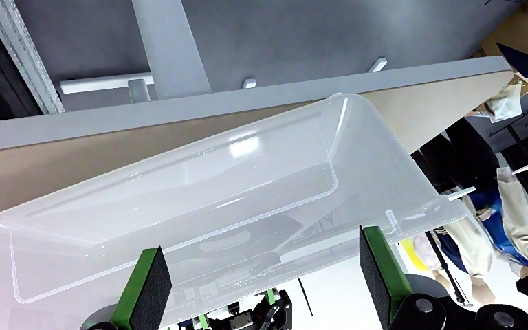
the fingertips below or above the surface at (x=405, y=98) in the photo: below
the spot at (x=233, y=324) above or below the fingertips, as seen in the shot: below
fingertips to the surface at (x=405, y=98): 12.5 centimetres right / 2.3 centimetres up / 16.0 centimetres forward
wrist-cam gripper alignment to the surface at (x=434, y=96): 16.0 centimetres right / 2.0 centimetres up
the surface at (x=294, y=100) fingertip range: 11.3 centimetres
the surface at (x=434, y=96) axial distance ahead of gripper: 18.0 centimetres
